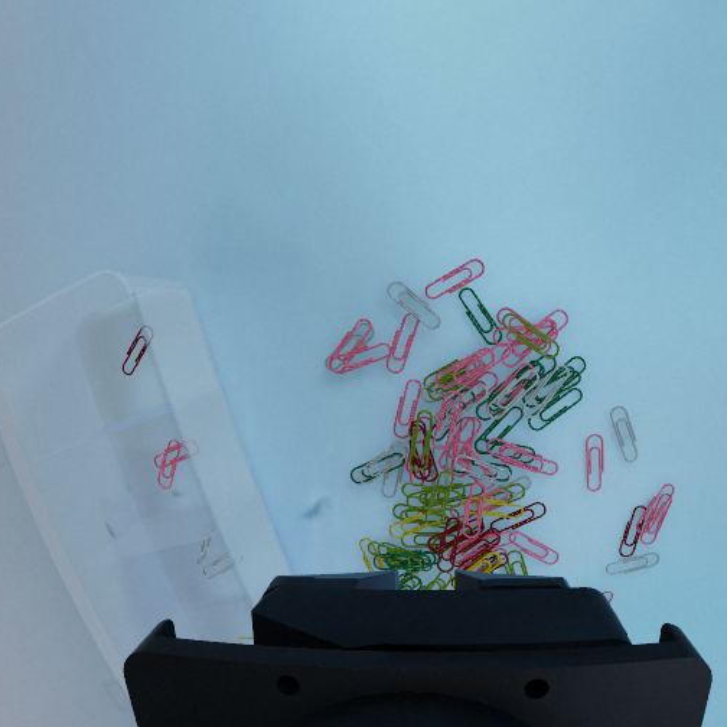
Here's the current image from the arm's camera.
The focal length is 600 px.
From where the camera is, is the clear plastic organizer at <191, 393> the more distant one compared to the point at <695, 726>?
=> Yes
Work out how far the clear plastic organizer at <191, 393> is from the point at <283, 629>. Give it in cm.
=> About 16.0 cm
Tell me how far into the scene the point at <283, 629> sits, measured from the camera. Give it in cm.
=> About 10.2 cm
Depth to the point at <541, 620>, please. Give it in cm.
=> About 9.5 cm
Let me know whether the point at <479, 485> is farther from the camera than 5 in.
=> Yes
